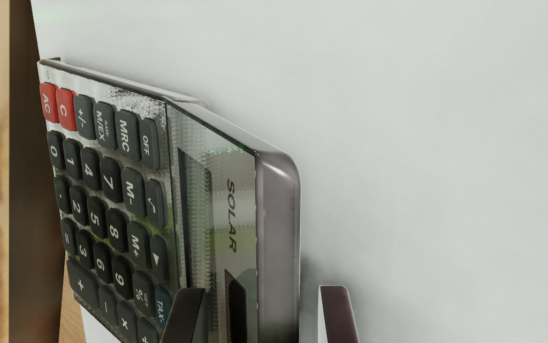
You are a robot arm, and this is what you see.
In the wrist image, what vertical offset does point <87, 50> have from the end effector's pointing axis, in millimeters?
Up 51 mm

In this image, is point <258, 20> less than 100 mm from the tips of the fingers?
Yes

What's the sideways correction so the jaws line up with point <35, 180>, in millimeters?
Left 152 mm

Determine if point <87, 50> is positioned left of the end effector.
Yes

Compute the distance along the gripper's forward axis from the finger tips to point <35, 180>. Answer in millimeters.
219 mm

How far to go forward till I'm level with point <87, 50>, in millimeters?
91 mm

